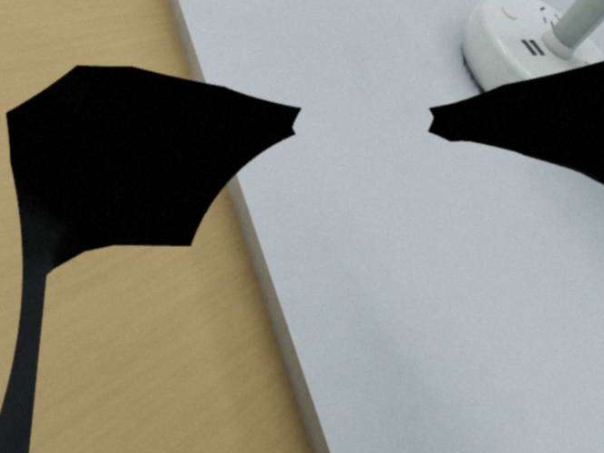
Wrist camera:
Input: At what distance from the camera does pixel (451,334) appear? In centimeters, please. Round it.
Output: 15 centimeters.
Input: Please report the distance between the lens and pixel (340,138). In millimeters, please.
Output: 191 millimeters.
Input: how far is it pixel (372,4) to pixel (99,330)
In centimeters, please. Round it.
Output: 24 centimeters.
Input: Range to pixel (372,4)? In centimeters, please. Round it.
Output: 26 centimeters.
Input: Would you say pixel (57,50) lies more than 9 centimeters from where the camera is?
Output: Yes.
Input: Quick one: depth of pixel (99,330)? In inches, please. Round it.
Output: 6 inches.
